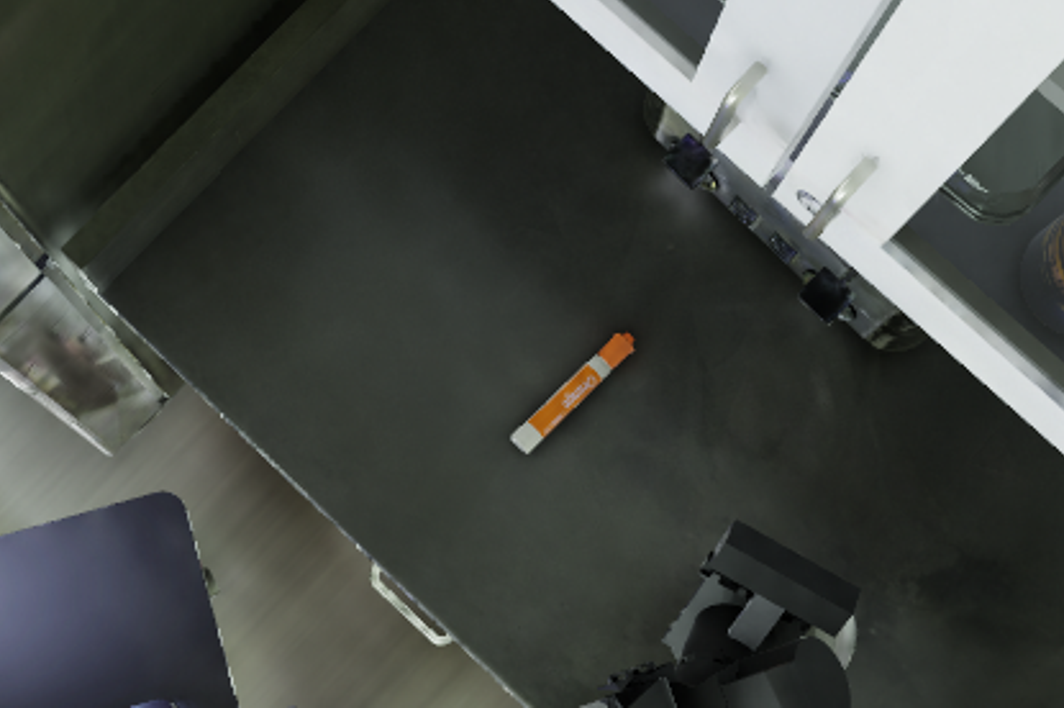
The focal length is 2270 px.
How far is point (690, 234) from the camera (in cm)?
175.6
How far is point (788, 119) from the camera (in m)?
1.164
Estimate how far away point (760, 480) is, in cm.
171.4
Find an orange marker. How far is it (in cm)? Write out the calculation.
Location: (532, 434)
Edges: (518, 445), (605, 361)
Size in the image = sqrt((605 - 518)**2 + (445 - 361)**2) = 121 px
Physical size ~ 9.2 cm
Depth = focal length * physical size / size in the image = 2270 * 9.2 / 121 = 172.6 cm
